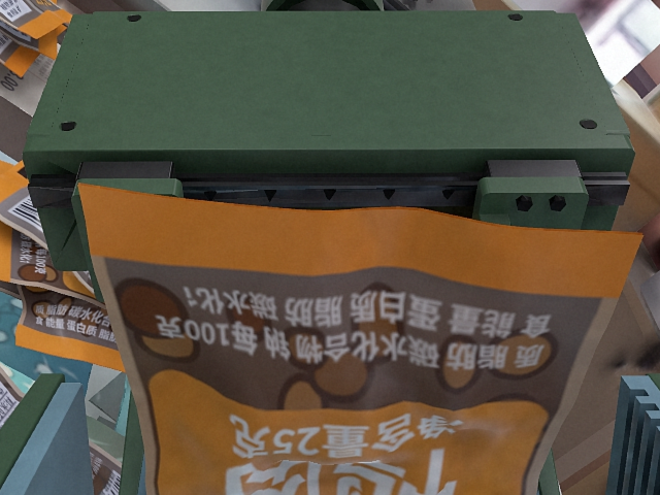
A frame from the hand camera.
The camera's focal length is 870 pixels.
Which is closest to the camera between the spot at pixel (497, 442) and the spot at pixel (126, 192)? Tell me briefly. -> Should be the spot at pixel (126, 192).
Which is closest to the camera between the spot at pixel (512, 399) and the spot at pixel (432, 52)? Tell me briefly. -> Should be the spot at pixel (512, 399).
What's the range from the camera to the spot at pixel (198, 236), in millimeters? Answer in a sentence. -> Its depth is about 117 mm.
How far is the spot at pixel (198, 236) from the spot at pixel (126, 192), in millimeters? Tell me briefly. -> roughly 11 mm
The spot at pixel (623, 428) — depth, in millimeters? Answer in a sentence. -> It's about 127 mm away.
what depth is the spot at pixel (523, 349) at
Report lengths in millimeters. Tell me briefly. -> Somewhere near 124 mm.
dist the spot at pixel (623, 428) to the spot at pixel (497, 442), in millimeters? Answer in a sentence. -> They're about 20 mm apart.
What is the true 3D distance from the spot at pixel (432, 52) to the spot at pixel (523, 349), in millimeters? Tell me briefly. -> roughly 145 mm
